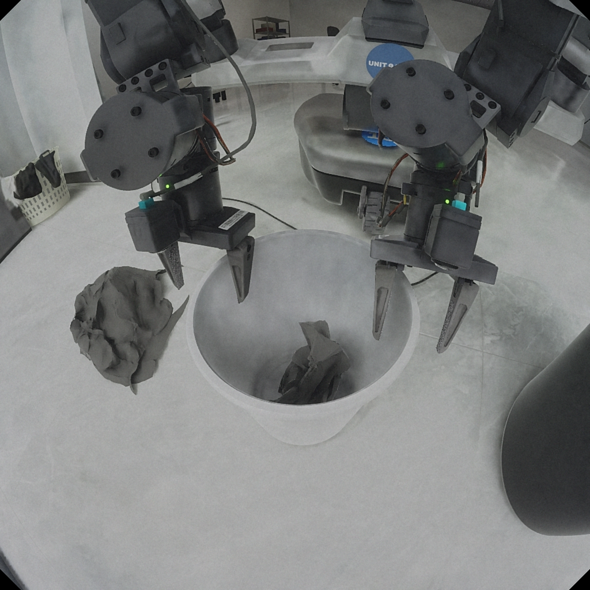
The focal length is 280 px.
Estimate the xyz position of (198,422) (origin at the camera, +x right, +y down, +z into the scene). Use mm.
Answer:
(-162, 213, 413)

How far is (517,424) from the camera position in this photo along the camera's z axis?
301mm

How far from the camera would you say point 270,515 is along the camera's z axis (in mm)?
311

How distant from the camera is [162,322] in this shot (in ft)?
1.808

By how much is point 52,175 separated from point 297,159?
4.159 ft

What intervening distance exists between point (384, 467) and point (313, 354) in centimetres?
24.0

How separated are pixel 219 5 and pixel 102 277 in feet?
2.024

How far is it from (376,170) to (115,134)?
52.7cm

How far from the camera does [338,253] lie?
0.339 metres

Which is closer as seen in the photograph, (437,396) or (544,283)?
(437,396)

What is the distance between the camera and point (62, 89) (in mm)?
779

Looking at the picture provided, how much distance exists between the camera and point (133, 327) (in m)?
0.513

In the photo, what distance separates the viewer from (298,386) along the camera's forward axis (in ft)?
0.992

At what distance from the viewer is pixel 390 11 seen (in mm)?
269

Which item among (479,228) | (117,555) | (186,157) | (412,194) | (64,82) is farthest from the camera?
(64,82)

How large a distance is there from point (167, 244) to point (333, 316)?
27.6 centimetres

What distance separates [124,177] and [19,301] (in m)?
1.024

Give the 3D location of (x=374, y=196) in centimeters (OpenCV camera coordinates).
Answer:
(17.9, -22.2, 58.4)

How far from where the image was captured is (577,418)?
6.85 inches

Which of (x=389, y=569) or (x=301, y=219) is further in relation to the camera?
(x=301, y=219)

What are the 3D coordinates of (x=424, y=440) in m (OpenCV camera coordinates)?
(0.208, 0.234, 0.370)

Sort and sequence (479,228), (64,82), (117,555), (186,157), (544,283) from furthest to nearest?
(64,82)
(544,283)
(117,555)
(186,157)
(479,228)

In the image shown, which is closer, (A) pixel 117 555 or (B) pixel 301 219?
(A) pixel 117 555
